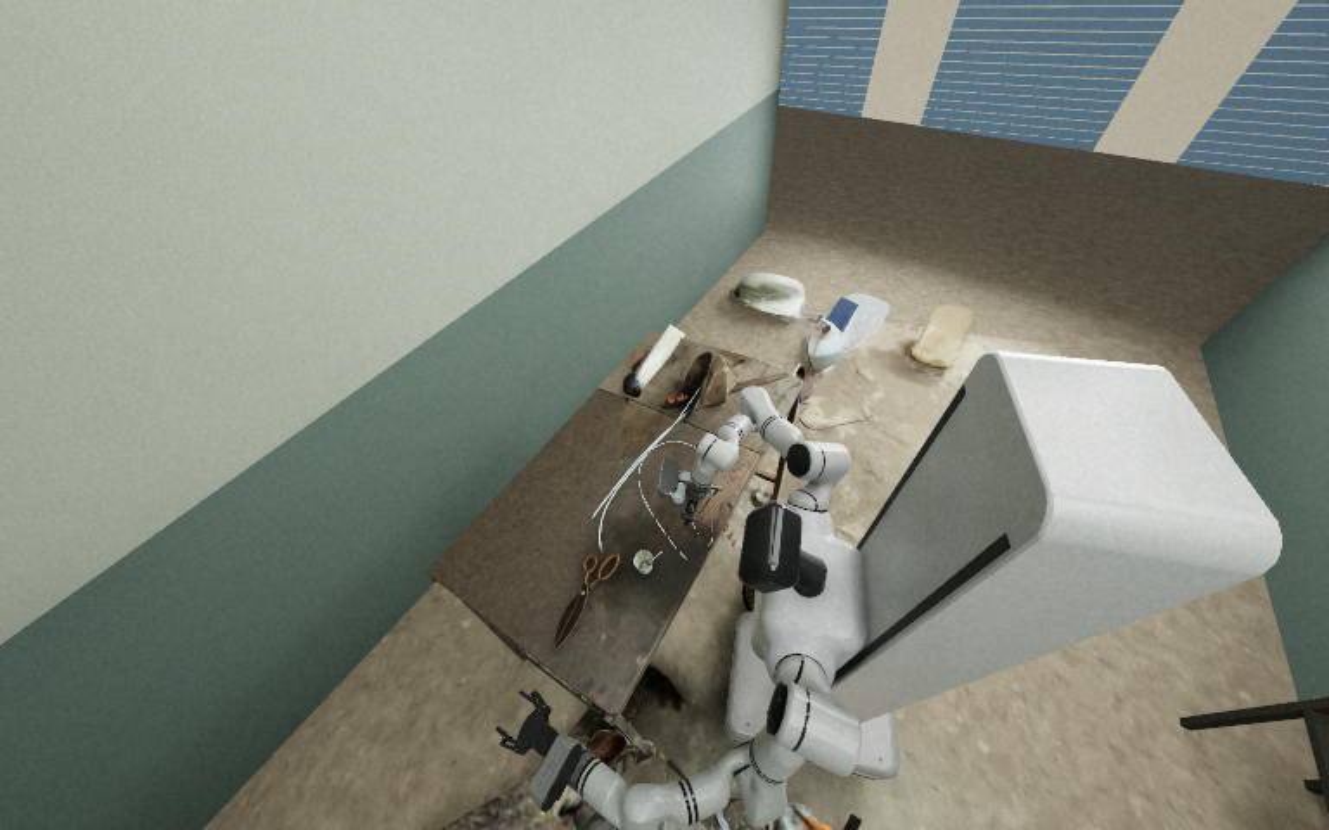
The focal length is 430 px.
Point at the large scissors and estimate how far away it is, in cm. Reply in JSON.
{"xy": [568, 621], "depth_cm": 109.8}
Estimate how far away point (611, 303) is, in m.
2.380
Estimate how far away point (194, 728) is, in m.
1.317
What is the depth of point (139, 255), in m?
0.891
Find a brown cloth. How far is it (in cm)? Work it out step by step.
Position in the image: (713, 393)
Opposite edges: (694, 411), (722, 356)
Apparent span = √((722 - 694)² + (411 - 356)²) = 62 px
True span ≈ 21.3 cm
Distance = focal length · true span / apparent span = 430 · 21.3 / 62 = 147.7 cm
